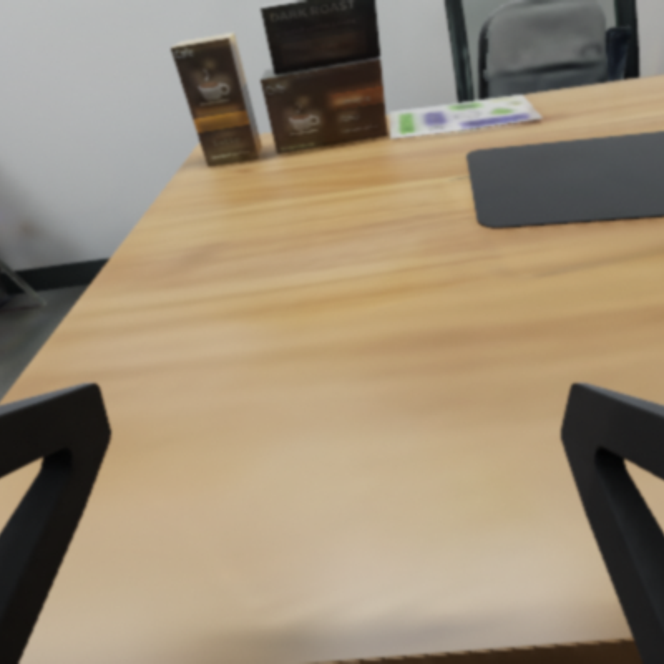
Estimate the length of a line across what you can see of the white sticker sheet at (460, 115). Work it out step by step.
Actual size ≈ 19.8 cm
Edge pixels: (390, 125), (532, 106)
Size in pixels = sqrt((532 - 390)^2 + (125 - 106)^2) = 143 px
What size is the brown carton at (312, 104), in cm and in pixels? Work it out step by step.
Actual size ≈ 15.5 cm
Edge pixels: (267, 112), (383, 94)
Size in pixels = sqrt((383 - 267)^2 + (112 - 94)^2) = 117 px
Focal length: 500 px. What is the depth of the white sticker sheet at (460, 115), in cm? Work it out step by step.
Depth = focal length * actual size / size in pixels = 500 * 19.8 / 143 = 69.2 cm
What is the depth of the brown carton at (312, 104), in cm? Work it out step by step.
Depth = focal length * actual size / size in pixels = 500 * 15.5 / 117 = 66.2 cm
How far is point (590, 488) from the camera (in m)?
0.096
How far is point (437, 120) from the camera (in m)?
0.700
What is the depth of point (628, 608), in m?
0.085
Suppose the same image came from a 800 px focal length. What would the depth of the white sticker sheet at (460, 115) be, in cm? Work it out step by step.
Depth = focal length * actual size / size in pixels = 800 * 19.8 / 143 = 110.8 cm
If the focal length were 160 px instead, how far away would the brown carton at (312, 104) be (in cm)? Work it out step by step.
Depth = focal length * actual size / size in pixels = 160 * 15.5 / 117 = 21.2 cm
